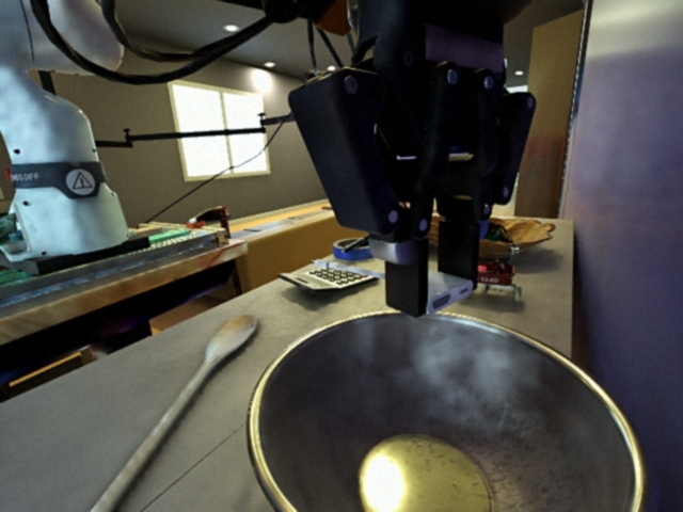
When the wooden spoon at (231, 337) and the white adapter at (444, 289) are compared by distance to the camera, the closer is the white adapter.
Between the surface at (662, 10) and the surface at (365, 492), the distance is 0.44 meters.
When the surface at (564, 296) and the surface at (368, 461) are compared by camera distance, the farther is the surface at (564, 296).
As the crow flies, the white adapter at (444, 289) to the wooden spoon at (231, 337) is 0.31 meters.
